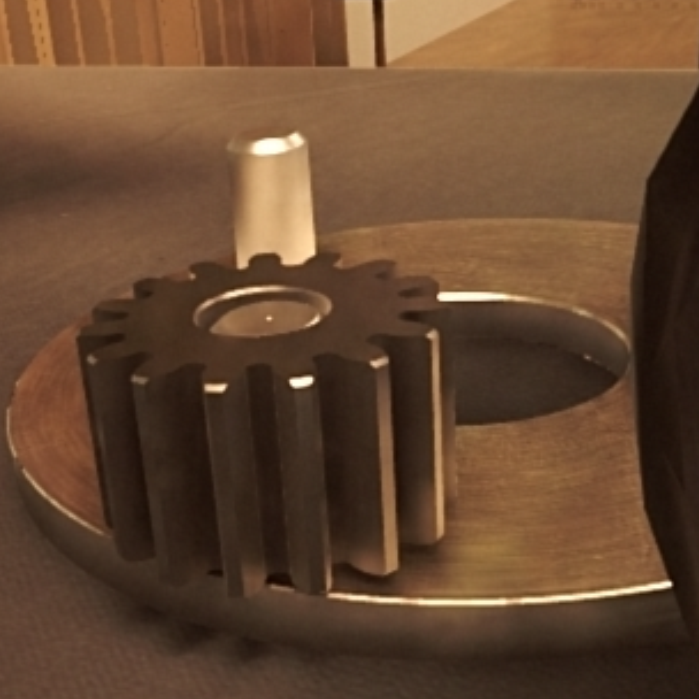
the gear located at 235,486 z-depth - 13 cm
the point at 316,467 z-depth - 13 cm
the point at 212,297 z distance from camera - 15 cm
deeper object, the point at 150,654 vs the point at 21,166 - the point at 21,166
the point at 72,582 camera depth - 16 cm
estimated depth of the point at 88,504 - 17 cm
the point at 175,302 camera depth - 15 cm
